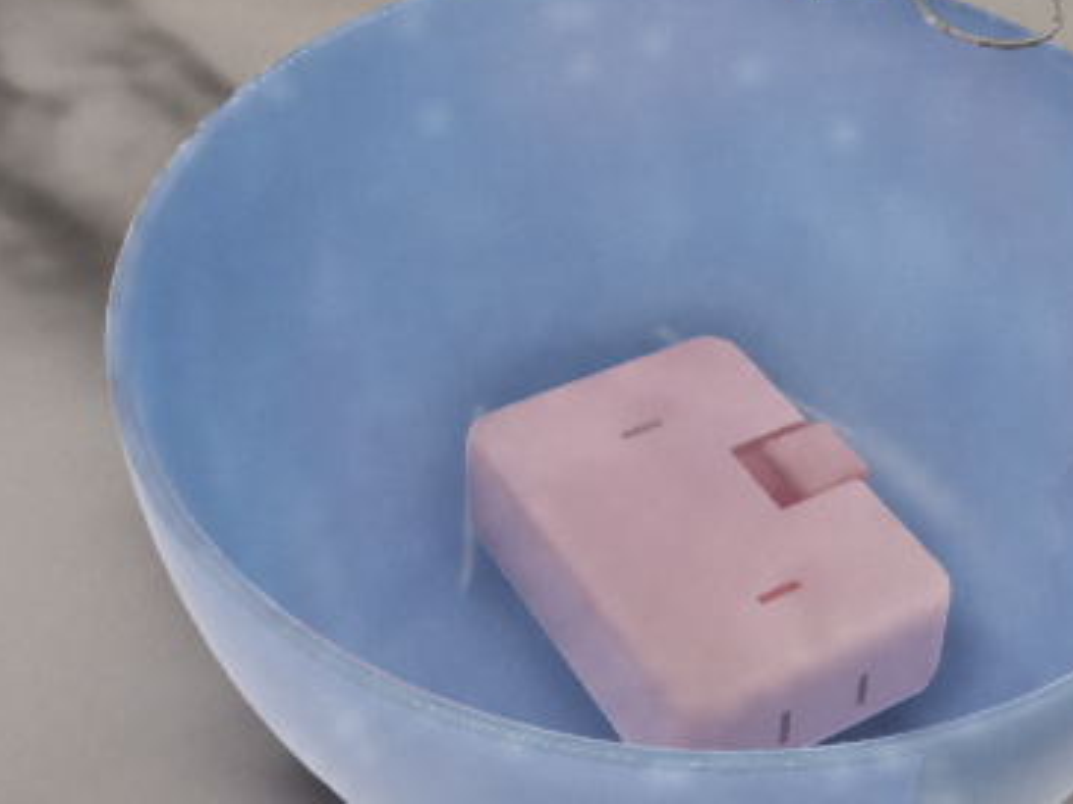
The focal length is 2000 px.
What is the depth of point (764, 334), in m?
0.330
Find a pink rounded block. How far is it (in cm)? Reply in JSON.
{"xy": [596, 484], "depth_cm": 28.4}
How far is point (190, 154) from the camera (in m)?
0.259
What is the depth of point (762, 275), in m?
0.329
